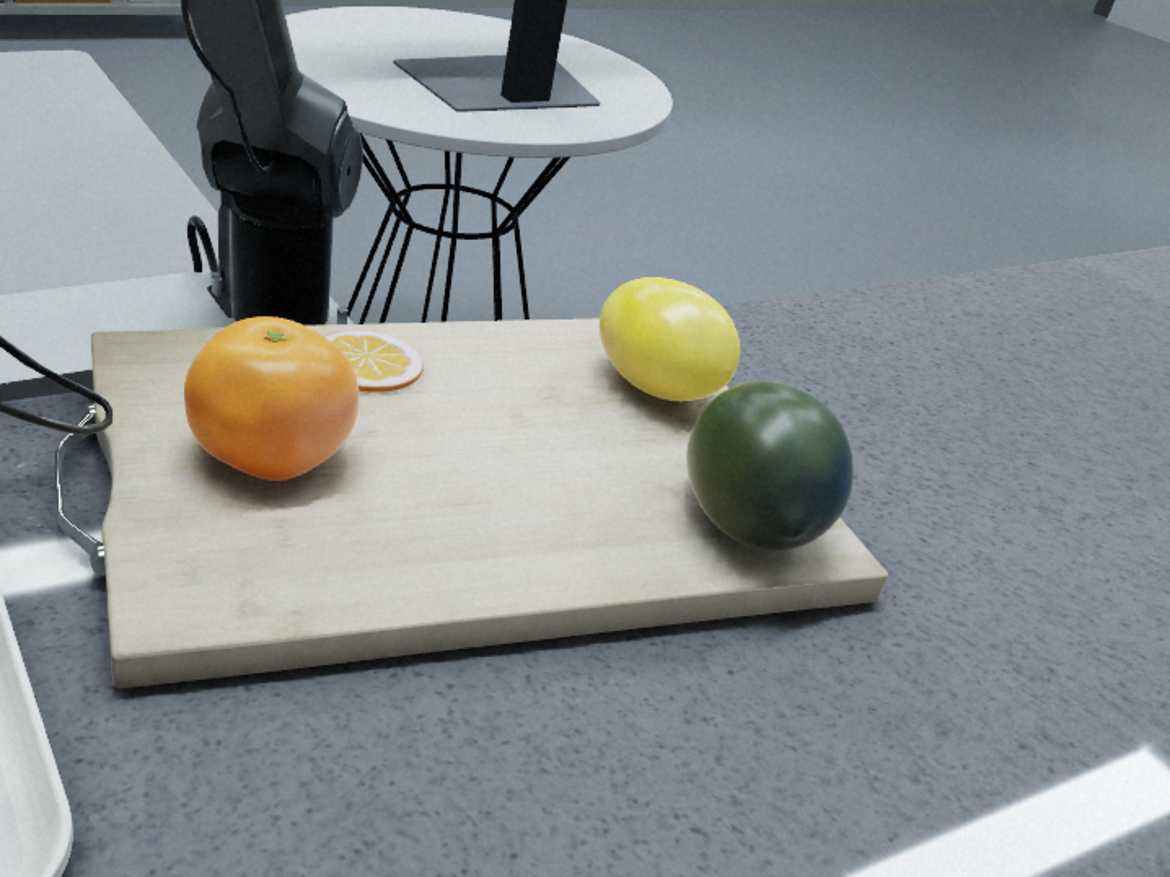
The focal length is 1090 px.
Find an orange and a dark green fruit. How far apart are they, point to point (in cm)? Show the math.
Orange: at (266, 423), depth: about 43.5 cm
Dark green fruit: at (791, 450), depth: about 43.1 cm
Difference in the image plane: about 20.8 cm
Depth difference = 43.5 - 43.1 = 0.4 cm
Distance = sqrt(difference in the image plane^2 + depth difference^2) = sqrt(20.8^2 + 0.4^2) = 20.8 cm
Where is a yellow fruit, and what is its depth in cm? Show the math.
Position in the image: (652, 346)
Edges: (601, 339), (739, 339)
Size in the image = 739 - 601 = 138 px
Physical size: about 6.8 cm
Depth = focal length * physical size / size in the image = 1090 * 6.8 / 138 = 53.7 cm
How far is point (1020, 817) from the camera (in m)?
0.394
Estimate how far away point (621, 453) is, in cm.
51.7
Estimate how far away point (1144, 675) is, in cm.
46.4
